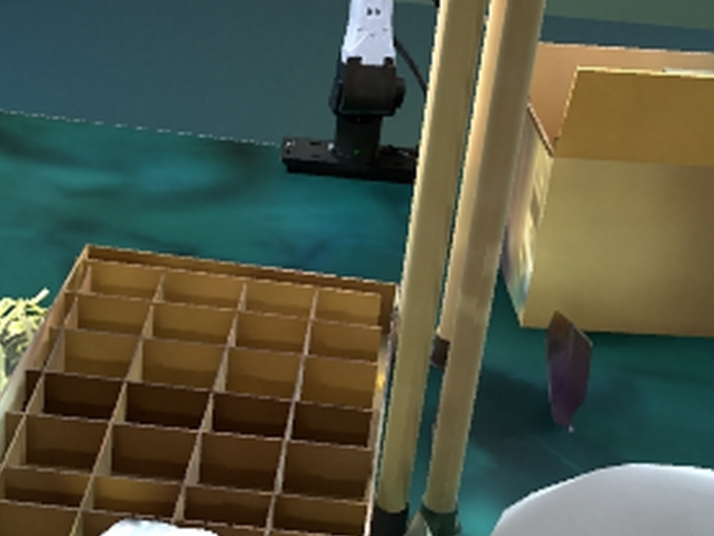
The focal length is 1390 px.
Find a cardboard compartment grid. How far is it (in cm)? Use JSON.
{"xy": [195, 335], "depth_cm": 144.6}
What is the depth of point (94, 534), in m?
1.16
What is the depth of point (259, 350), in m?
1.38
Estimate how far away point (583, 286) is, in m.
1.53
